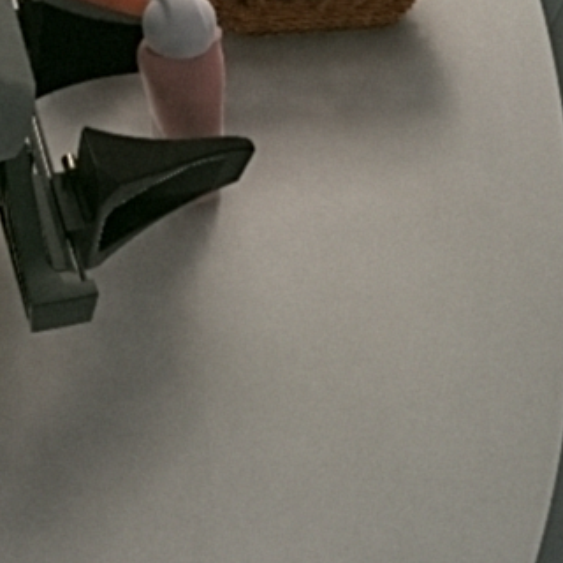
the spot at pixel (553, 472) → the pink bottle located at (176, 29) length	0.263 metres
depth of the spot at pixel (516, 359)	0.248 metres
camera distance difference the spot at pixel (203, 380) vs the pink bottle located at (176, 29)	0.071 metres
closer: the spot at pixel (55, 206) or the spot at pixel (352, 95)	The spot at pixel (55, 206)
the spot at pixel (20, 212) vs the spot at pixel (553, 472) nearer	The spot at pixel (20, 212)
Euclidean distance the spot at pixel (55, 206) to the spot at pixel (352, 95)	0.210 metres
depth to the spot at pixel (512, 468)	0.227 metres
